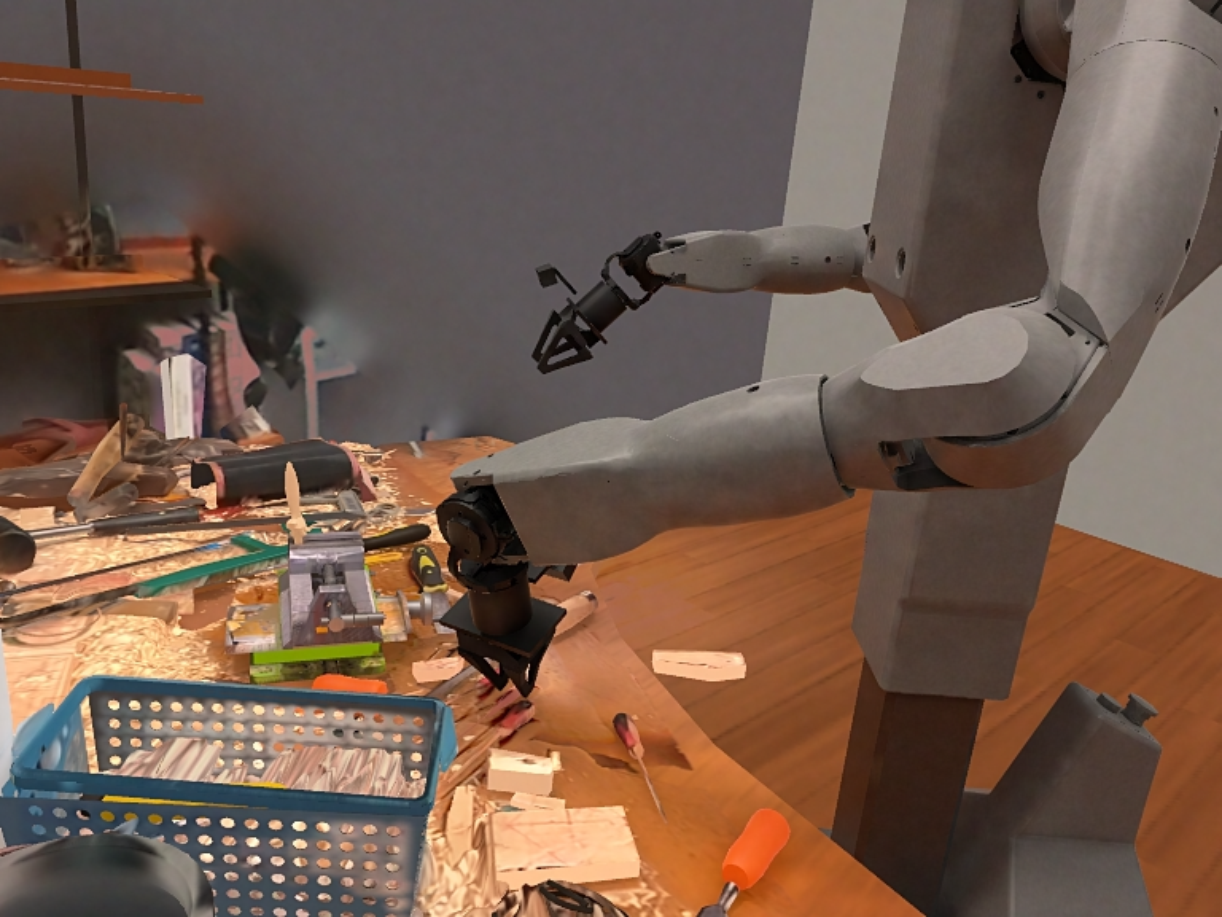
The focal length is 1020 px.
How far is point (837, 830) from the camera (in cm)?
140.5
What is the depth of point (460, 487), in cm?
87.5
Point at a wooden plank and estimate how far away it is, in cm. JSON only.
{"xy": [599, 846], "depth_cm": 80.5}
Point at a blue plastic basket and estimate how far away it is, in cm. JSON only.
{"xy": [54, 782], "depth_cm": 66.0}
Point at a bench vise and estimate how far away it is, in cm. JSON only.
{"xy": [320, 636], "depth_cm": 95.9}
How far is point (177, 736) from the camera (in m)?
0.789
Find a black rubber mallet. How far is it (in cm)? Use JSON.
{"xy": [18, 553], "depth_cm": 114.1}
